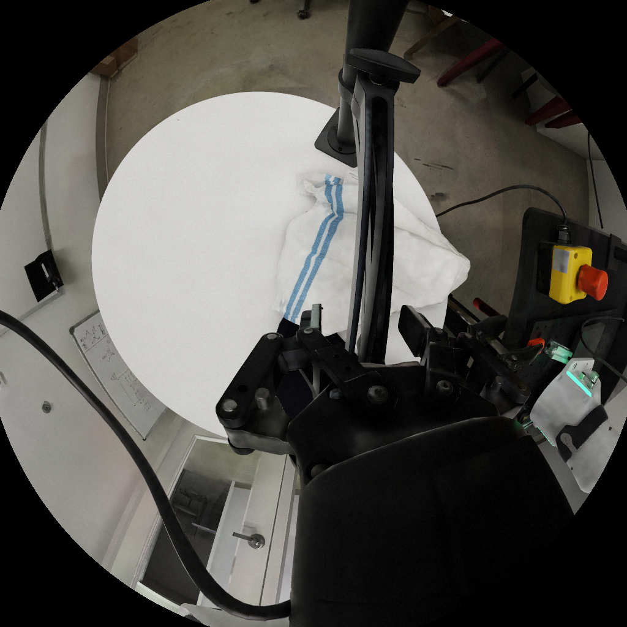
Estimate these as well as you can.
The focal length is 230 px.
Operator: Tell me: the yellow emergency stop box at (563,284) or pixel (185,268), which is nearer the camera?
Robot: the yellow emergency stop box at (563,284)
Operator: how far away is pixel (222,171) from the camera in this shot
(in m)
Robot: 0.310 m
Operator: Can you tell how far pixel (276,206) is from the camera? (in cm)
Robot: 33.6 cm
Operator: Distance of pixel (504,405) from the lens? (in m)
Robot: 0.069 m
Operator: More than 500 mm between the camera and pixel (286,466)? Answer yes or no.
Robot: yes
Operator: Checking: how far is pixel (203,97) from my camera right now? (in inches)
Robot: 27.5 in
